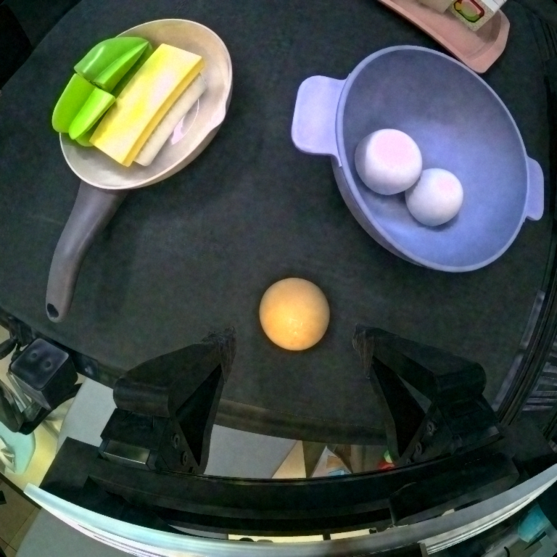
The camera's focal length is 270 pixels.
I want to know how far the white egg at column 381, row 157 is from the camera. (in metres) A rough figure will do. Digits only.
0.12
Between the spot at column 304, row 424 and the white egg at column 381, row 157, how far is it (metres)? A rough figure will do. Digits only.
0.19
Tell me the distance between the camera and the spot at column 513, row 336. (in metres) A rough figure will do. Digits only.
0.17
What is the Euclidean distance between the spot at column 193, row 365 and the spot at column 396, row 48 (metres)? A rough figure will do. Digits only.
0.17
What's the depth to the spot at column 52, row 93 (metres)? A rough figure will do. Digits only.
0.14
